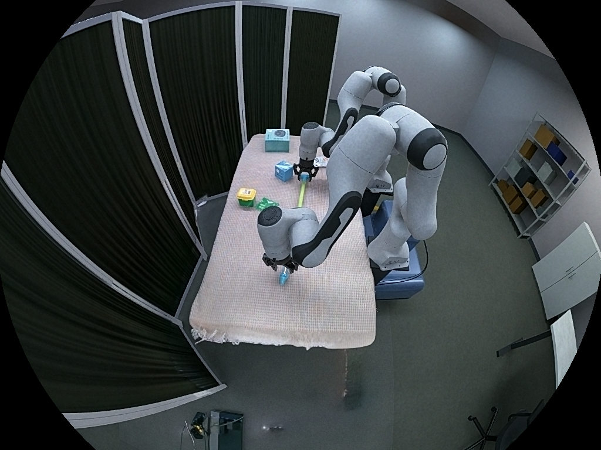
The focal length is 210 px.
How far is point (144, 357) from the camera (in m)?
0.532
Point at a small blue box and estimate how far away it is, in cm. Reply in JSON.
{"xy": [284, 169], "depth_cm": 111.9}
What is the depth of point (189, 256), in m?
1.356
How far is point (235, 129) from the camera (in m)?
1.502
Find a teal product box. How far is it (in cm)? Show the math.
Location: (278, 142)
Endpoints: (264, 140), (289, 140)
Span in pixels = 289 - 264 = 25 px
Actual span ≈ 15.9 cm
Depth = focal length · actual span / span in pixels = 210 · 15.9 / 25 = 133.6 cm
